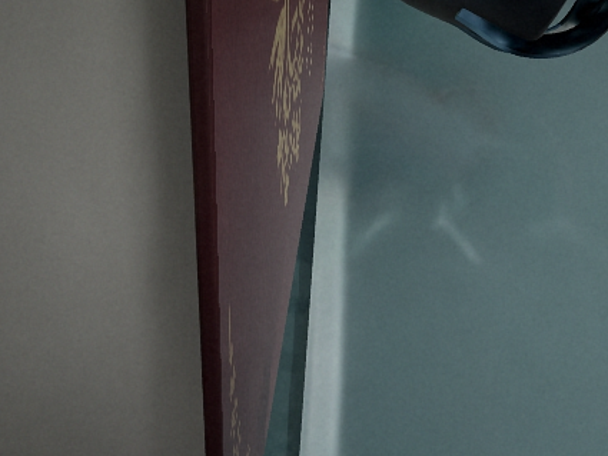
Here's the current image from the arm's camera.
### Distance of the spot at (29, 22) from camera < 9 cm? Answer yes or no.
yes

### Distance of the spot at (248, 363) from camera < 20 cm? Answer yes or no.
yes

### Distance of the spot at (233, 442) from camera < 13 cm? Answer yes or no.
yes

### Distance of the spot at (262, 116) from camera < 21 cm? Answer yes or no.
yes

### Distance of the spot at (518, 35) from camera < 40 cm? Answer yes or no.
no

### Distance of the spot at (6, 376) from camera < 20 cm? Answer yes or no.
yes

